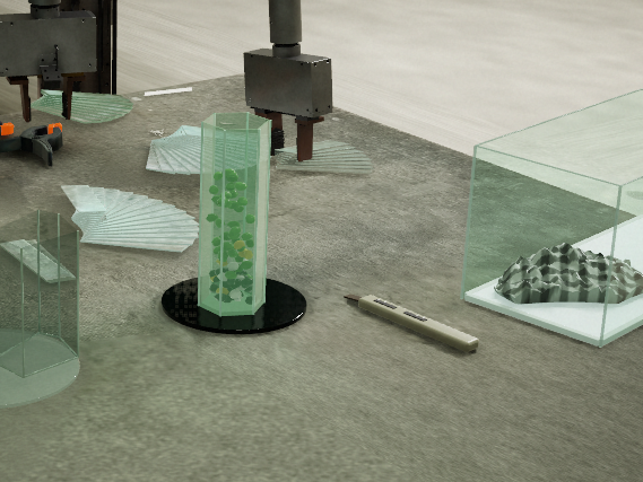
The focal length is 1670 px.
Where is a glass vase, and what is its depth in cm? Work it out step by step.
Position in the image: (241, 165)
Opposite edges: (229, 315), (236, 113)
Size in the image = √((236 − 229)² + (315 − 113)²) = 202 px
Physical size ≈ 24.0 cm
Distance = focal length × physical size / size in the image = 1670 × 24.0 / 202 = 198.4 cm
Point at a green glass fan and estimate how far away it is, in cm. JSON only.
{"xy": [336, 158], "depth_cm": 256.3}
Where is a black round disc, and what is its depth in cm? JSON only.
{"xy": [271, 318], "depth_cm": 198.2}
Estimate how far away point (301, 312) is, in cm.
200.5
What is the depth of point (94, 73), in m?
3.293
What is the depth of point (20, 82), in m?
2.457
